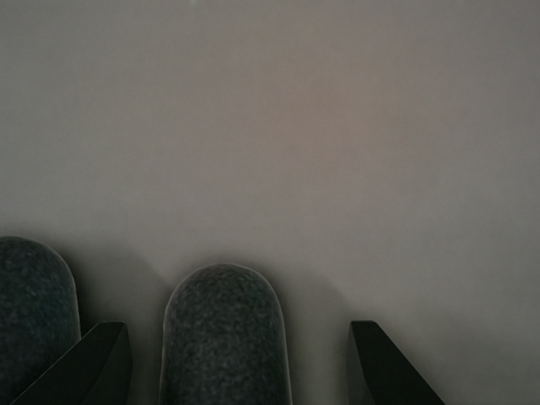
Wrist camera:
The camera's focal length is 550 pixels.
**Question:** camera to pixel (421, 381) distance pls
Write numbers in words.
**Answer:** Seven centimetres

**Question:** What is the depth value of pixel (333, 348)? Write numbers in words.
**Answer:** Eleven centimetres

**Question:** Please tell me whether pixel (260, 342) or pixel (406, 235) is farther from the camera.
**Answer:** Pixel (406, 235)

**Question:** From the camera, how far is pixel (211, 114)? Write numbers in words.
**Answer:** Eleven centimetres

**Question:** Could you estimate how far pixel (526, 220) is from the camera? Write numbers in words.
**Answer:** Eleven centimetres

